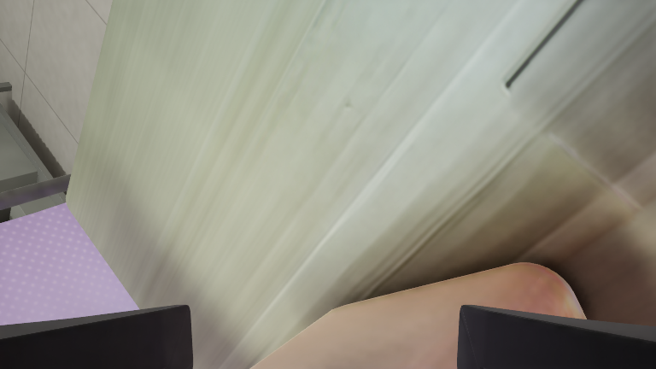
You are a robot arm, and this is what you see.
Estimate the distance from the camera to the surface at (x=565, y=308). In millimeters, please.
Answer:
236
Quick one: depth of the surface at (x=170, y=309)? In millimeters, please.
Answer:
87
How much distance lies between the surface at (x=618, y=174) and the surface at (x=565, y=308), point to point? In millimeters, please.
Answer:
67
